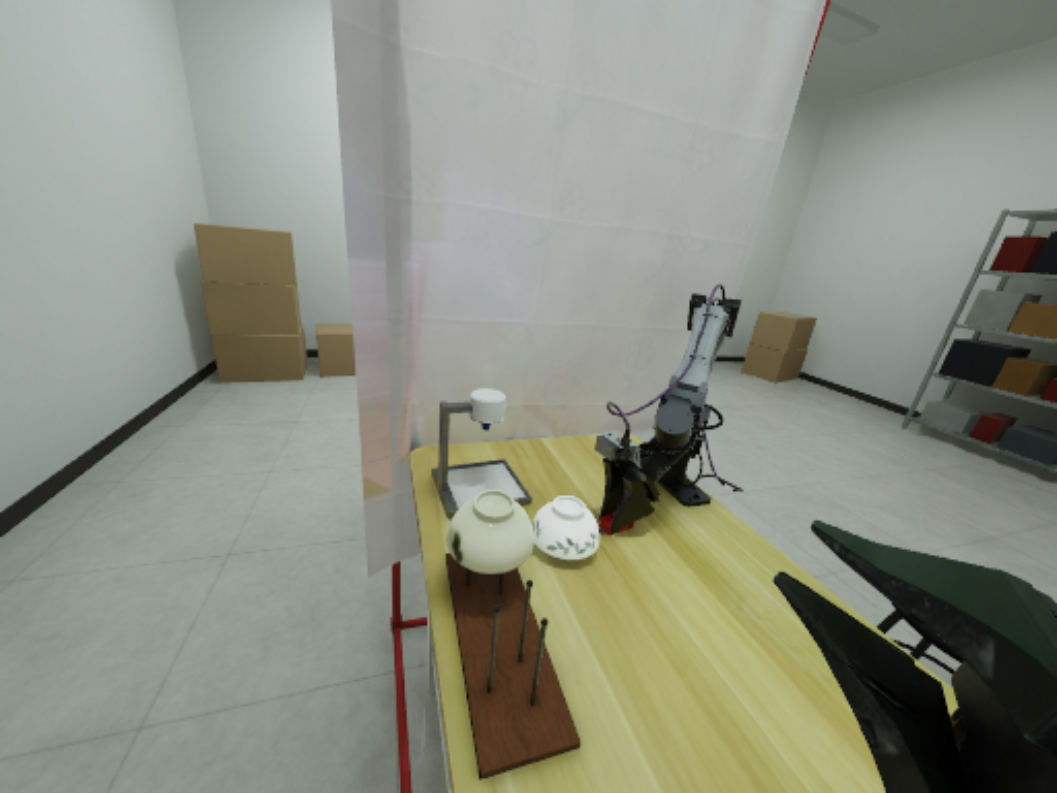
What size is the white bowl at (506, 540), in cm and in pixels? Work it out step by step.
Real size ≈ 10.1 cm
Edges: (461, 565), (521, 506)
Apparent size = √((521 - 461)² + (565 - 506)²) = 84 px
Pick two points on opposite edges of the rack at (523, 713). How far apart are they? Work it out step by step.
Real size ≈ 10.0 cm
Edges: (462, 667), (548, 652)
Apparent size = √((548 - 462)² + (667 - 652)²) = 87 px
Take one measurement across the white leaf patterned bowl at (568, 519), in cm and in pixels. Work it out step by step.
Real size ≈ 10.3 cm
Edges: (543, 507), (591, 555)
Apparent size = √((591 - 543)² + (555 - 507)²) = 68 px
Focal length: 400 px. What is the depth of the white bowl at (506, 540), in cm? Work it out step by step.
Depth = focal length · real size / apparent size = 400 · 10.1 / 84 = 48.1 cm
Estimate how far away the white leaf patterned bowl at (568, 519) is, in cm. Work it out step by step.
Depth = focal length · real size / apparent size = 400 · 10.3 / 68 = 60.6 cm
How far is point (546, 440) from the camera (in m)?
1.015
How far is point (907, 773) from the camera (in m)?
0.154
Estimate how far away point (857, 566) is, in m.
0.199
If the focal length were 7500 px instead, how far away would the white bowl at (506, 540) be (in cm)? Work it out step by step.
Depth = focal length · real size / apparent size = 7500 · 10.1 / 84 = 901.8 cm
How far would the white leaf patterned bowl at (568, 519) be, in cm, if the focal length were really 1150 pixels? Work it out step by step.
Depth = focal length · real size / apparent size = 1150 · 10.3 / 68 = 174.2 cm
